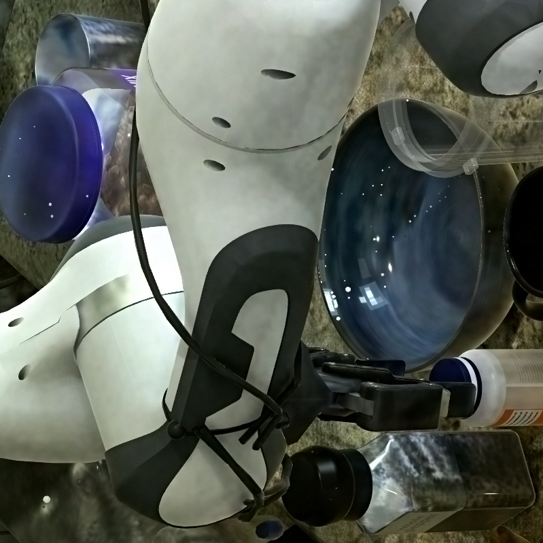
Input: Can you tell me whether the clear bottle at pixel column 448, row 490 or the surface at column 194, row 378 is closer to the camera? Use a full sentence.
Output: Between the clear bottle at pixel column 448, row 490 and the surface at column 194, row 378, the one closer to the camera is the surface at column 194, row 378.
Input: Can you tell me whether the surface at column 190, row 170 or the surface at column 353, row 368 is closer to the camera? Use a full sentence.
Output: Between the surface at column 190, row 170 and the surface at column 353, row 368, the one closer to the camera is the surface at column 190, row 170.
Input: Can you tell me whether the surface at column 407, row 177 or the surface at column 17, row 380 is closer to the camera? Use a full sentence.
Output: Between the surface at column 407, row 177 and the surface at column 17, row 380, the one closer to the camera is the surface at column 17, row 380.
